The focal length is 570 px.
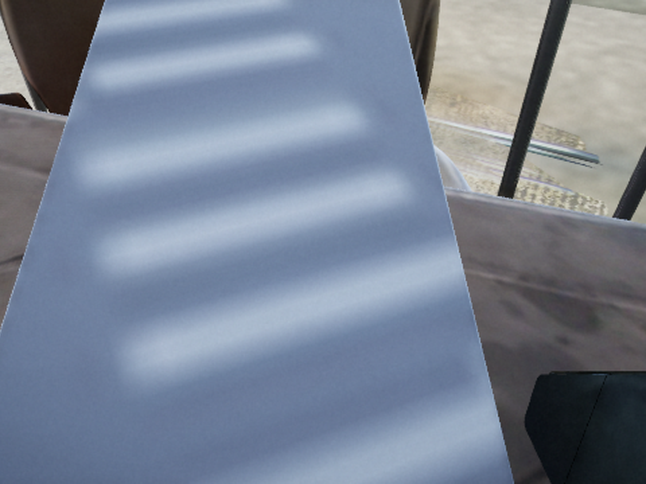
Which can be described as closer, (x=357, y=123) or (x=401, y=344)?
(x=401, y=344)

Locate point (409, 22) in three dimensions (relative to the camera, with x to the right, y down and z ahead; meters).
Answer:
(0.070, -0.177, 0.463)

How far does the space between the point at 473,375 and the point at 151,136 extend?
0.189ft

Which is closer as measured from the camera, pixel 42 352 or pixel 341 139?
pixel 42 352

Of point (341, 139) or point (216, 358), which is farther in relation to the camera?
point (341, 139)

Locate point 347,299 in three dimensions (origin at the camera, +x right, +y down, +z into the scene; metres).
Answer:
(0.003, 0.007, 0.075)

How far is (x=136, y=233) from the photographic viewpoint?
76mm

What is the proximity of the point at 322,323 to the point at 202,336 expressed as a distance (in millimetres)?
15

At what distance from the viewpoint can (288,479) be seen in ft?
0.199

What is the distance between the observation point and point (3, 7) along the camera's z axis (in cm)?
50.4

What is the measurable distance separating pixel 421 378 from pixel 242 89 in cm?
5.6

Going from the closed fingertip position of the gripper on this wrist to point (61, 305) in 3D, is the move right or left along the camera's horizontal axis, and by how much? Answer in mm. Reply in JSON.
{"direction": "left", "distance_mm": 23}

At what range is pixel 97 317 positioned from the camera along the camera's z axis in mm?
68

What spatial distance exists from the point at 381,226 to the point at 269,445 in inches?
1.38

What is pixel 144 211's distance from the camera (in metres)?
0.078

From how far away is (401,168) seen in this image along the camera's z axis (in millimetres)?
90

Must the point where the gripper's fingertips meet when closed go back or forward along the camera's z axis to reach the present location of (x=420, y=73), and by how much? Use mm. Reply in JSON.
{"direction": "forward", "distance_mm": 386}

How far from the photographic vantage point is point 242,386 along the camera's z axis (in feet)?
0.216

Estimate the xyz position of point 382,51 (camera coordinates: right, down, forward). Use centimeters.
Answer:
(1.1, -3.5, 10.6)

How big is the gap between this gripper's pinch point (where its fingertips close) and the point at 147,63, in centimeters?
5.5

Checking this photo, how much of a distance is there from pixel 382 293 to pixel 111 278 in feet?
0.117

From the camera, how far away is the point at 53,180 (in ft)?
0.258

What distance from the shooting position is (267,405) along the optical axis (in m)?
0.065

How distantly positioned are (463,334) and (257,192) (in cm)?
3.5

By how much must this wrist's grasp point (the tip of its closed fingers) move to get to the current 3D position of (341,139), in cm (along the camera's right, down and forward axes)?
(1.2, -3.6, 0.1)
